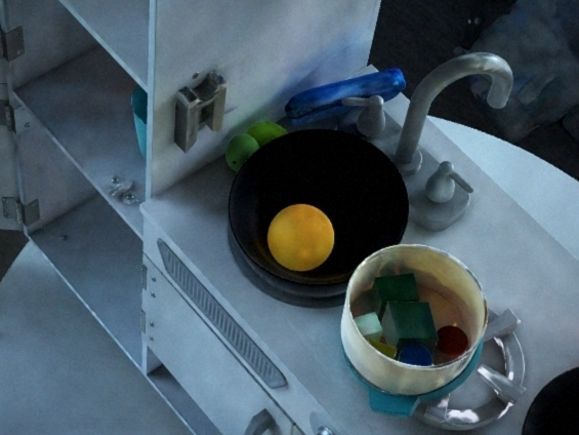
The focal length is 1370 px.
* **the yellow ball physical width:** 6 centimetres
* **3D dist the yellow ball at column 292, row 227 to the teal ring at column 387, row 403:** 19 centimetres
